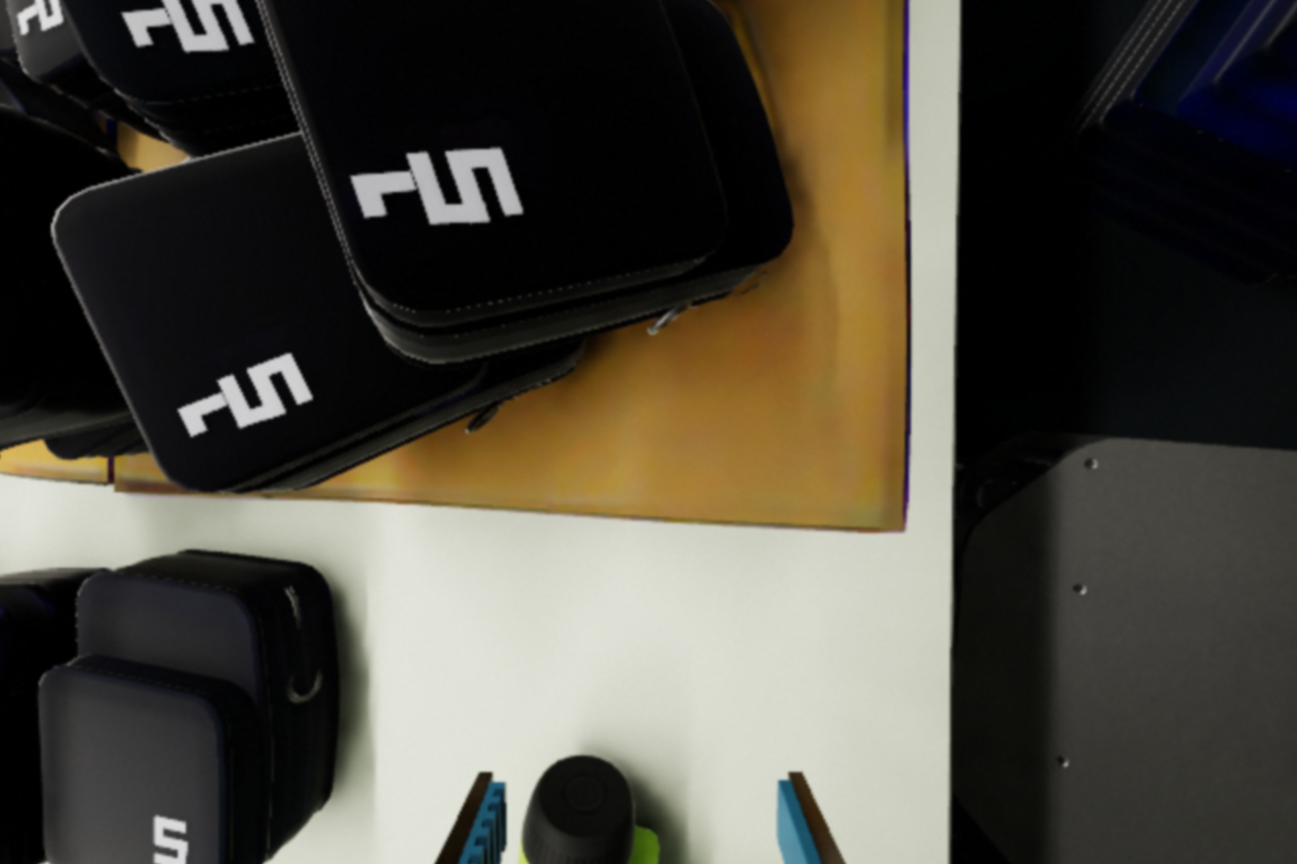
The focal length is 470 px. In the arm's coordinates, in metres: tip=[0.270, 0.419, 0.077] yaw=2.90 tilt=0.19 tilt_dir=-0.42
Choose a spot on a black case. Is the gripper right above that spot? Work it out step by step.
Black case: at (225, 640)
Spot straight below the gripper: (693, 580)
Offset right in the image ~ -0.256 m
Offset up in the image ~ -0.031 m
Image right, in the arm's axes = (cos(yaw), sin(yaw)) = (cos(2.90), sin(2.90)) = (-0.971, 0.239)
Image up, in the arm's axes = (-sin(yaw), cos(yaw)) = (-0.239, -0.971)
Move = offset right * image right + offset up * image up = -0.256 * (-0.971, 0.239) + (-0.031) * (-0.239, -0.971) = (0.256, -0.031) m
Goal = tip + move = (0.270, 0.419) + (0.256, -0.031) = (0.526, 0.388) m
Length of the move = sqrt(0.256**2 + (-0.031)**2) = 0.258 m
Lined up (within 0.02 m)? 0.258 >= 0.02, so no
